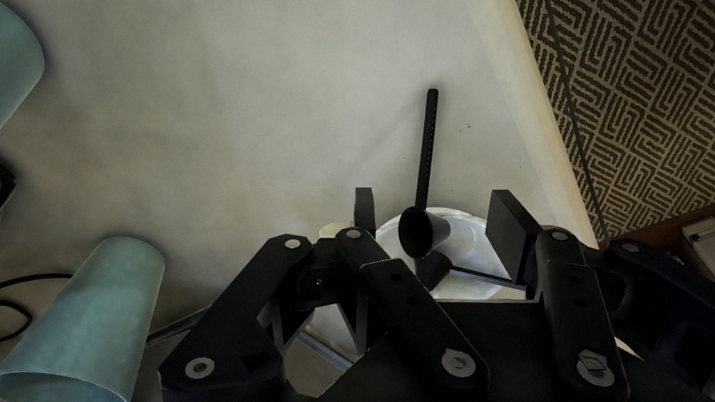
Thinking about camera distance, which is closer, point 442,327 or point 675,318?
point 442,327

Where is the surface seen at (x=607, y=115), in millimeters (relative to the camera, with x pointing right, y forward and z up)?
(802, 1309, 276)

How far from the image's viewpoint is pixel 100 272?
12.60 inches

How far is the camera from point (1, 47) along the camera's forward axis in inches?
8.20

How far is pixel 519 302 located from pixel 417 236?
192 mm

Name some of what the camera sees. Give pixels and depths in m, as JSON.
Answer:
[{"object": "blue cup", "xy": [94, 349], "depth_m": 0.277}, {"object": "black measuring spoon", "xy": [423, 241], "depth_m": 0.293}, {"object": "black power cord", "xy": [6, 302], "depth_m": 0.426}]

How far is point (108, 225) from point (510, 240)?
33.7 centimetres

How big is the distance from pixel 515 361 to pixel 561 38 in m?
1.28

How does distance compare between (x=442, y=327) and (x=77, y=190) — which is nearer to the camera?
(x=442, y=327)

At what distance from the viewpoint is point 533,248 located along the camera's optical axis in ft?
0.44

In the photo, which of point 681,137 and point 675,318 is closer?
point 675,318

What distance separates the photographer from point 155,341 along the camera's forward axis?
44.6 cm

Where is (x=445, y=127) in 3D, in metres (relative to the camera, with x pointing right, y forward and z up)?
(0.060, 0.280, 0.051)

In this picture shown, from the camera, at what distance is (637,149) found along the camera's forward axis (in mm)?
1403

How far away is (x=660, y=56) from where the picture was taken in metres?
1.18

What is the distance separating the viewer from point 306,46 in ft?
0.79

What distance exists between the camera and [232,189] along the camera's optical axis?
1.051ft

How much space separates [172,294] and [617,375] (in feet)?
1.40
